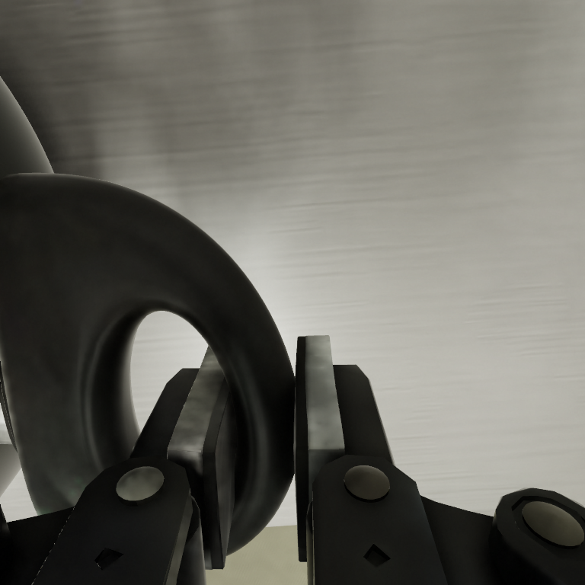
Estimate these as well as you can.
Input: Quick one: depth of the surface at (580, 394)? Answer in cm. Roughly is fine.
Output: approx. 21 centimetres
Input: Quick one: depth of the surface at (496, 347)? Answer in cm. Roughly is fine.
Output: approx. 20 centimetres
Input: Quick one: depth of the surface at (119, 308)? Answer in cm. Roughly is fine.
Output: approx. 7 centimetres
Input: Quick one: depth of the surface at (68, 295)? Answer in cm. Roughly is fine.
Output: approx. 7 centimetres
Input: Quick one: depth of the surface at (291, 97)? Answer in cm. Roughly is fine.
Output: approx. 16 centimetres
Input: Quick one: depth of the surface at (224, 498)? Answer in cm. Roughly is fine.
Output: approx. 7 centimetres
